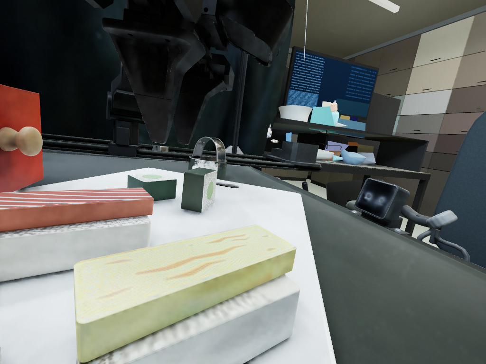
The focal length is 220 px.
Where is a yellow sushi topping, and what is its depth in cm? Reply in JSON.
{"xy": [177, 287], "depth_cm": 6.0}
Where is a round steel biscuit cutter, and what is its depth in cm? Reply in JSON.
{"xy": [204, 162], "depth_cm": 38.3}
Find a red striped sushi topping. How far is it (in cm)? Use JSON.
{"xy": [118, 206], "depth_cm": 12.0}
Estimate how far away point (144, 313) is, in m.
0.054
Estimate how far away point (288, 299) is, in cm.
8.1
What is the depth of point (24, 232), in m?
0.097
